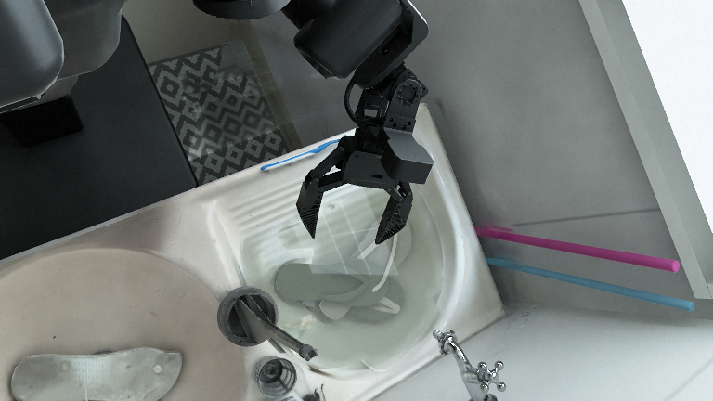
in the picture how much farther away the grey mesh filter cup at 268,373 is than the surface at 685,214 Approx. 16.3 centimeters
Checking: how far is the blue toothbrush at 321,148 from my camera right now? Approx. 96.0 centimeters
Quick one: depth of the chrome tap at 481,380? Approx. 74.4 centimeters
